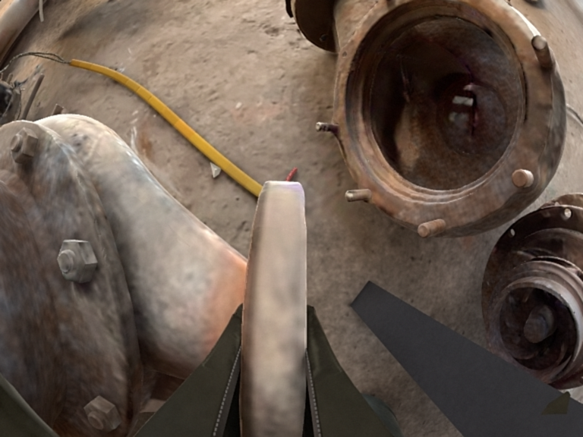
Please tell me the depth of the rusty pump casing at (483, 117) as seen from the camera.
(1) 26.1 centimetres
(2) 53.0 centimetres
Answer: (1)
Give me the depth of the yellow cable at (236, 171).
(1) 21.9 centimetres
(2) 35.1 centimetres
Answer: (2)
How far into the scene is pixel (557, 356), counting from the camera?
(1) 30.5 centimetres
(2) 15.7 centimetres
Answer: (2)
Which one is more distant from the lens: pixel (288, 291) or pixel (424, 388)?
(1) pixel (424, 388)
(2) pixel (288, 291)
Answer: (1)
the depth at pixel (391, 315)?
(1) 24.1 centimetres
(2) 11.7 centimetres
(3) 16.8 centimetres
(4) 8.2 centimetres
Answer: (1)
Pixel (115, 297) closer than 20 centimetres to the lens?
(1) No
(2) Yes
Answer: (2)
